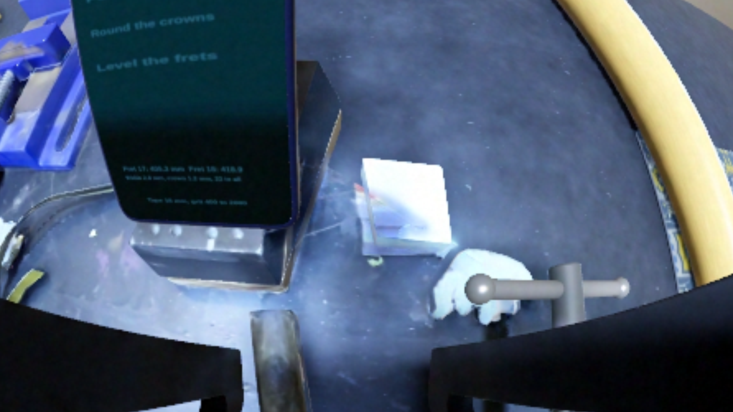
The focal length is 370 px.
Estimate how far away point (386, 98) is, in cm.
23.0
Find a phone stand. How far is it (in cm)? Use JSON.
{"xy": [246, 251], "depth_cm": 13.2}
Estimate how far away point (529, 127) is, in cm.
22.2
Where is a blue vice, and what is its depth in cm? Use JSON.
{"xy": [12, 124], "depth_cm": 19.5}
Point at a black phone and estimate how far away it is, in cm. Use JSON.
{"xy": [165, 2], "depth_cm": 8.8}
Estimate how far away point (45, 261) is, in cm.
18.4
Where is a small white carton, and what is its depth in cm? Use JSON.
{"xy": [397, 224], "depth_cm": 17.6}
